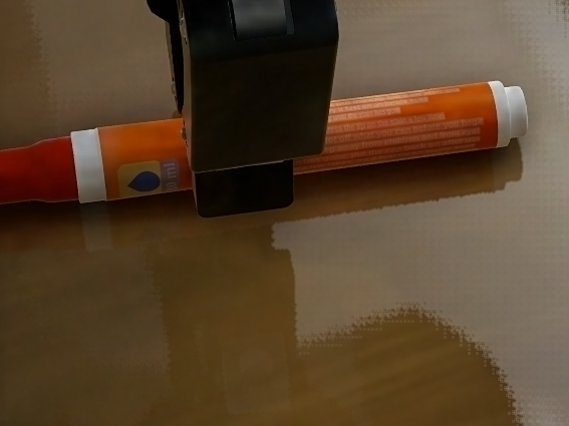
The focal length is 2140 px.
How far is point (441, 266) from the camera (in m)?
0.49
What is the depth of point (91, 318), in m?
0.48
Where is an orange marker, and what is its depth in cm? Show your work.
Location: (446, 114)
Edges: (403, 92), (412, 158)
Span in pixels = √((412 − 403)² + (158 − 92)²) = 67 px
True span ≈ 1.6 cm
Distance = focal length × true span / span in pixels = 2140 × 1.6 / 67 = 51.1 cm
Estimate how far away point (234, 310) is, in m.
0.48
